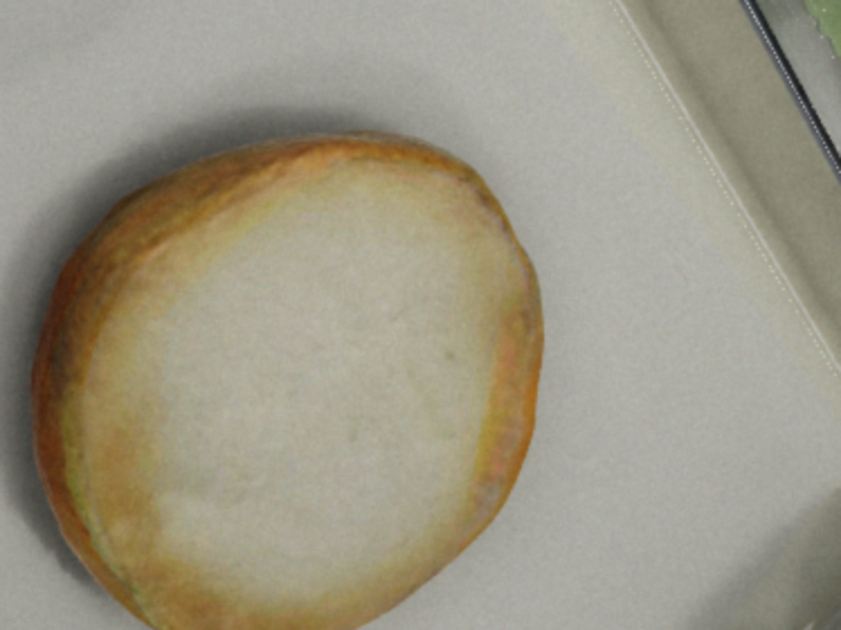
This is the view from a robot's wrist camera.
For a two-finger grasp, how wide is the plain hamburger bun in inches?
Approx. 3.8 inches
